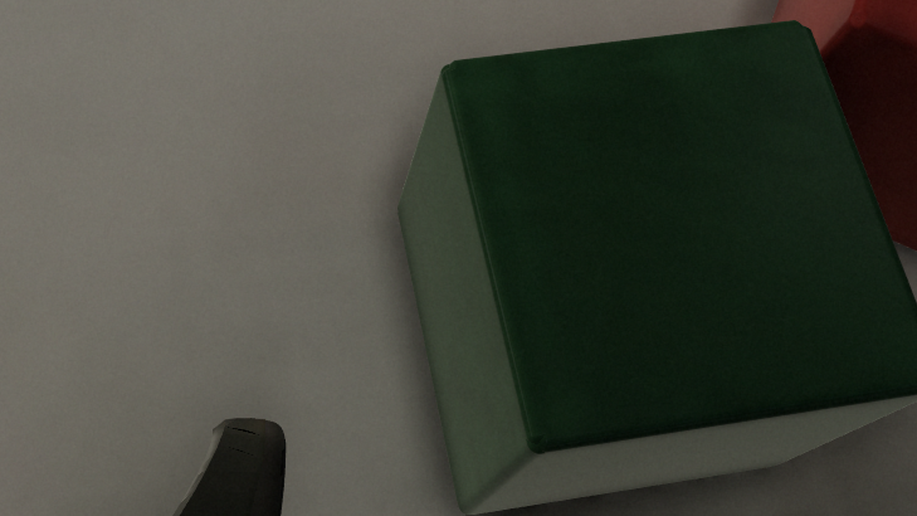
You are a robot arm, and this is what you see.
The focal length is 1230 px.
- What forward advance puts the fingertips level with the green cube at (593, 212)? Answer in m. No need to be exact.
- 0.04m
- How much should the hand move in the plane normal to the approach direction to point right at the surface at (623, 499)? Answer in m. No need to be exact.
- right: 0.01m, then down: 0.04m
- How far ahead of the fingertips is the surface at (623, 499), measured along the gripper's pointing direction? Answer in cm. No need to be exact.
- 5cm
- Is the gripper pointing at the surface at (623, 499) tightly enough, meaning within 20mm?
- no
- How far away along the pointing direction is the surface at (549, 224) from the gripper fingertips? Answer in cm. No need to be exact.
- 3cm
